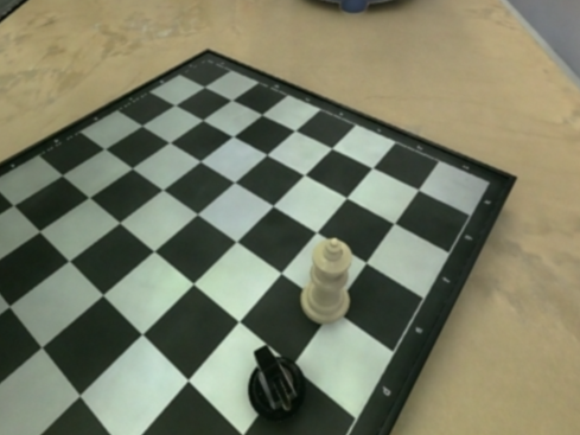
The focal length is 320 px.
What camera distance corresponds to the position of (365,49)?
38.2 cm

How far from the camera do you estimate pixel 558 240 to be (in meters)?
0.218

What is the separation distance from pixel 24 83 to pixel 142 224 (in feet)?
0.942

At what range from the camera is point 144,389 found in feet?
0.492

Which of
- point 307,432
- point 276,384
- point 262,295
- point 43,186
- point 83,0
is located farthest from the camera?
point 83,0

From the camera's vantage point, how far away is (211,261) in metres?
0.190

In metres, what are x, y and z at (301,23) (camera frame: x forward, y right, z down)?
(0.427, 0.016, -0.257)

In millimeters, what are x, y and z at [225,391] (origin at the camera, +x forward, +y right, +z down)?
(148, -30, 82)

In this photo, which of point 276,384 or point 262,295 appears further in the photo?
point 262,295

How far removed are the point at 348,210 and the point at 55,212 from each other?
0.644 feet

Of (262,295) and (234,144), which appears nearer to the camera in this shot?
(262,295)

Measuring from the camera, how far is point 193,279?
0.184 metres

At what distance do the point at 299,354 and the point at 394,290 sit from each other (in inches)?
2.47

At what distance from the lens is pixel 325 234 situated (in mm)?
200

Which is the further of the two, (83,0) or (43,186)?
(83,0)

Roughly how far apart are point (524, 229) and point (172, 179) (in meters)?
0.254

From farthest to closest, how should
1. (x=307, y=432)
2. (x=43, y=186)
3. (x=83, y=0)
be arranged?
(x=83, y=0)
(x=43, y=186)
(x=307, y=432)

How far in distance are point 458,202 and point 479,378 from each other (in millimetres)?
107

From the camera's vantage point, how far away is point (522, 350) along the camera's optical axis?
0.176m

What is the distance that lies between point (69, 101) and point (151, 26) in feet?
0.566

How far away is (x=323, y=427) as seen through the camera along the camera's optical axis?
139 mm

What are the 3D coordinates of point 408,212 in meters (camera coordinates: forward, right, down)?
(0.208, 0.078, -0.003)

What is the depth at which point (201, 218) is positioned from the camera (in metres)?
0.209
